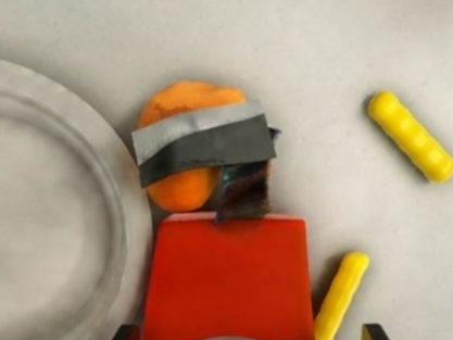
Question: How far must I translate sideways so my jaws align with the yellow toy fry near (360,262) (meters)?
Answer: 0.051 m right

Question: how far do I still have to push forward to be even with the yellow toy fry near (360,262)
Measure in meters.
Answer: 0.021 m

